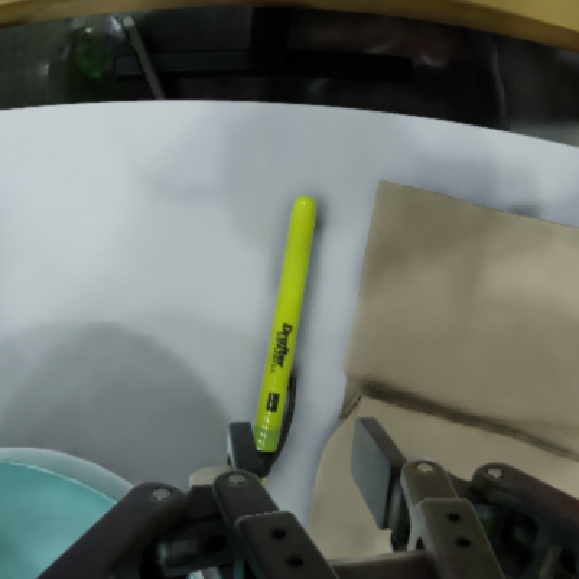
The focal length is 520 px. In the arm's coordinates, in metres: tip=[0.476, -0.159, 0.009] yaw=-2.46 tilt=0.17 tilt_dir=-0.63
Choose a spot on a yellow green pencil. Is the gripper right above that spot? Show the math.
Yellow green pencil: at (283, 355)
Spot straight below the gripper: (279, 403)
Gap right in the image ≈ 0.001 m
Gap up in the image ≈ 0.022 m
Image right, in the arm's axes = (cos(yaw), sin(yaw)) = (cos(-2.46), sin(-2.46)) = (-0.777, -0.630)
Image up, in the arm's axes = (-sin(yaw), cos(yaw)) = (0.630, -0.777)
Move = gap right × image right + gap up × image up = 0.001 × (-0.777, -0.630) + 0.022 × (0.630, -0.777) = (0.013, -0.018) m
Goal = tip + move = (0.476, -0.159) + (0.013, -0.018) = (0.489, -0.177) m
Distance to move = √(0.013² + (-0.018)²) = 0.022 m
Lined up (within 0.02 m)? 0.022 ≥ 0.02, so no
